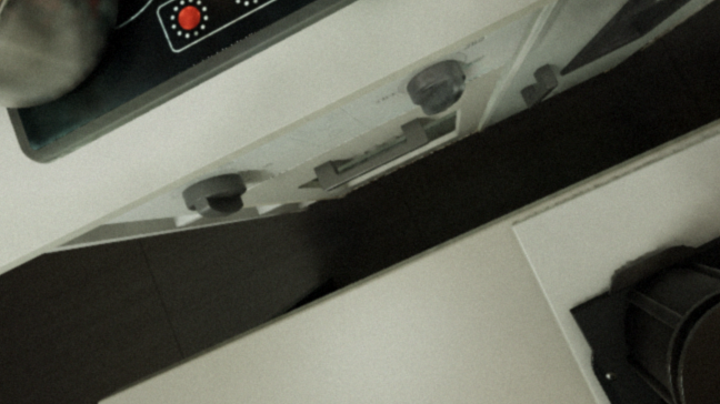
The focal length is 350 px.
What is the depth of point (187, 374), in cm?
30.9
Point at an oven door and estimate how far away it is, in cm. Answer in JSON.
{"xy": [371, 161], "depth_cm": 34.6}
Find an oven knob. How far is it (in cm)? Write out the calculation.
Position in the image: (447, 77)
Edges: (412, 100), (465, 74)
Size in the image = √((465 − 412)² + (100 − 74)²) = 59 px
Actual size ≈ 3.9 cm
Distance from the camera = focal length × actual size ÷ size in the image = 350 × 3.9 ÷ 59 = 23.1 cm
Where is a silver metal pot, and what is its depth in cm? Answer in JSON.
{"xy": [30, 26], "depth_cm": 14.9}
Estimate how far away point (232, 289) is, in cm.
76.4
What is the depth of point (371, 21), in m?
0.18
